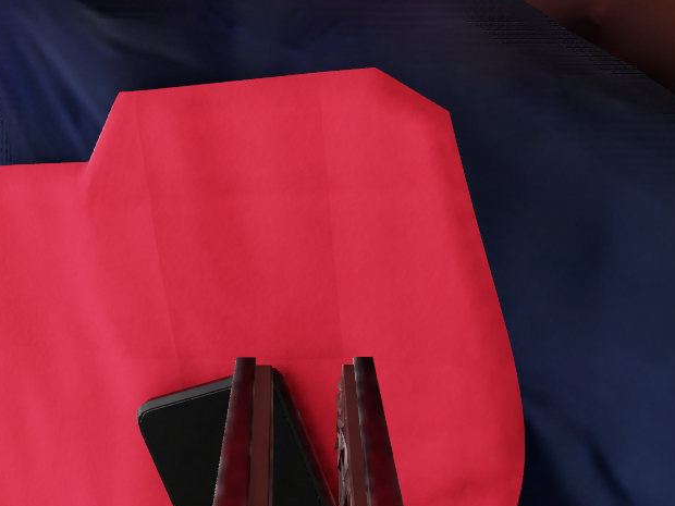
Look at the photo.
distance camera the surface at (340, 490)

137 mm.

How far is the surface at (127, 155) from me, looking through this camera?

279 mm.

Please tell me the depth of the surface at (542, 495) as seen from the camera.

329 mm.

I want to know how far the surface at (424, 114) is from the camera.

256 mm.

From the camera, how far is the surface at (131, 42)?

275 mm.

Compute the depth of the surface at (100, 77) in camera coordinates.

274 mm.

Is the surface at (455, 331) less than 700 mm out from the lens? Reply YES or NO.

YES.

